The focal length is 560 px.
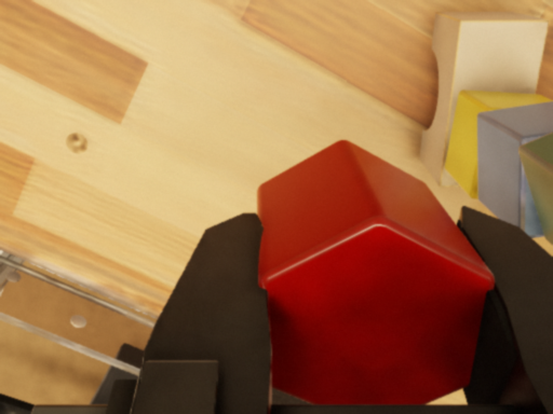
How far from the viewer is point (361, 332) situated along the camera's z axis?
0.092 m

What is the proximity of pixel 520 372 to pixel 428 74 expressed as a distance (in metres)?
0.164

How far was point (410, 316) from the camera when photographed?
0.091 meters

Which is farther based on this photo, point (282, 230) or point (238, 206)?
point (238, 206)

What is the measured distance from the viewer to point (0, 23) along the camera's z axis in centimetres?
21.2

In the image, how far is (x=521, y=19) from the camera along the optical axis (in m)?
0.184

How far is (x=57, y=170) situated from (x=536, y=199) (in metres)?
0.185

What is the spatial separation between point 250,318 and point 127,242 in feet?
0.585

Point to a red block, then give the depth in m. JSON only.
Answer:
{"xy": [349, 294], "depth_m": 0.089}

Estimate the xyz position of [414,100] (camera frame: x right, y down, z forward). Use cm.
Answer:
(5.5, -4.3, 22.5)

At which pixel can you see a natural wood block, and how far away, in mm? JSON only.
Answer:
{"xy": [482, 45], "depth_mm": 187}

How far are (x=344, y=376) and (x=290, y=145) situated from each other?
0.147 m

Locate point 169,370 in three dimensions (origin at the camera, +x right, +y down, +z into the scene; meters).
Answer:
(-0.014, 0.022, 0.074)

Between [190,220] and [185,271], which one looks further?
[190,220]

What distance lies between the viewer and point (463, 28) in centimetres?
18.4

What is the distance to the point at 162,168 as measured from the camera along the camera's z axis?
236 mm

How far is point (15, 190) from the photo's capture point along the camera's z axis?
0.240 meters

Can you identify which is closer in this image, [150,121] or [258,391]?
[258,391]

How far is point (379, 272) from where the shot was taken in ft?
0.287
